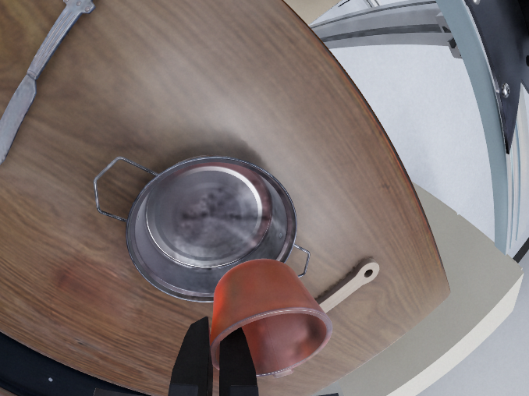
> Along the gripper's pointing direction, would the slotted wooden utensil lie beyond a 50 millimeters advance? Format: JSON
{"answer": true}
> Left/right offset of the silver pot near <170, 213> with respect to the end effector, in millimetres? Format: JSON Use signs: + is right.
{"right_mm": -32}
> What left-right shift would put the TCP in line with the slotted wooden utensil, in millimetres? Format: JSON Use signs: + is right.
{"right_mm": 118}
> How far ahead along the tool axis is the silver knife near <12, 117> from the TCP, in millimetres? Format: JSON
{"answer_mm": 56}
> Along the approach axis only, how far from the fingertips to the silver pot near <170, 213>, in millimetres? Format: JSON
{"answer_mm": 70}
